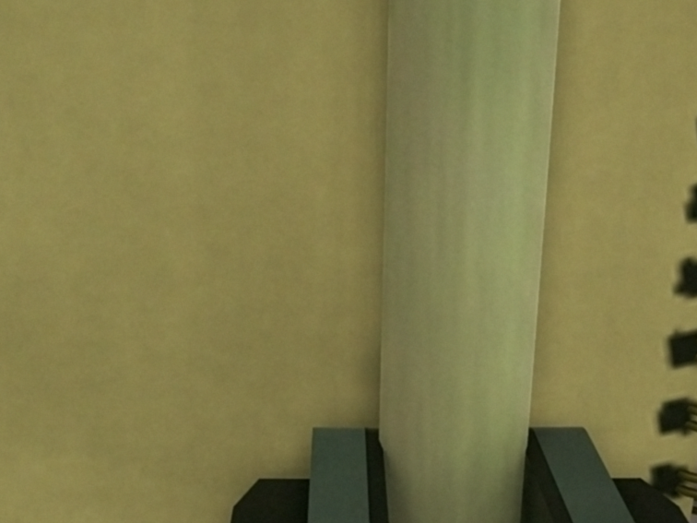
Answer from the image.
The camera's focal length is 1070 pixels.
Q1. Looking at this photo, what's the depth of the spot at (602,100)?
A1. 112mm.

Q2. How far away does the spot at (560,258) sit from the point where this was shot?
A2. 117mm.

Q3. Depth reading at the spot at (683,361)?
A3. 122mm.

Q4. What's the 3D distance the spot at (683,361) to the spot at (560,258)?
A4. 19mm.

